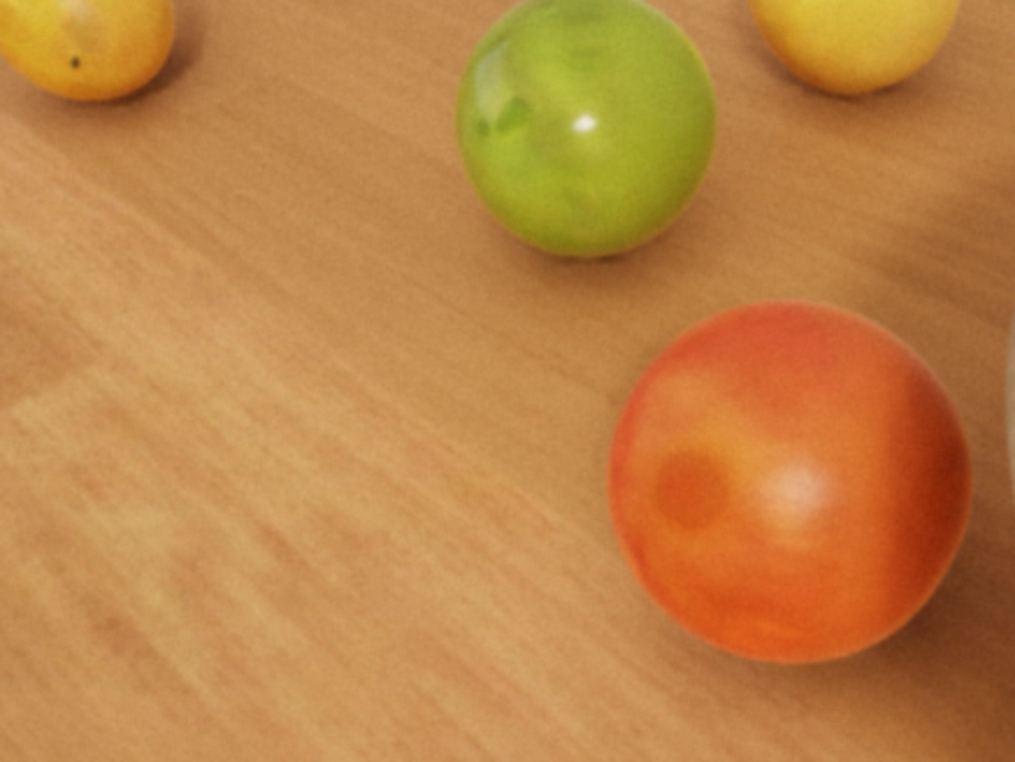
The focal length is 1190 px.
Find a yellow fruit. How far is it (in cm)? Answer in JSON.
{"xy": [114, 22], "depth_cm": 46.7}
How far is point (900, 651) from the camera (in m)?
0.282
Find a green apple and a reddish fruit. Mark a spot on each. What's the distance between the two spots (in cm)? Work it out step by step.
Green apple: pixel (591, 89), depth ~ 34.4 cm
Reddish fruit: pixel (751, 526), depth ~ 23.3 cm
Gap across the image ~ 11.7 cm
Depth gap = 34.4 - 23.3 = 11.1 cm
Distance = sqrt(gap across the image**2 + depth gap**2) = sqrt(11.7**2 + 11.1**2) = 16.1 cm
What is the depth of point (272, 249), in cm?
42.0
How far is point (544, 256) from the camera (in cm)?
40.7
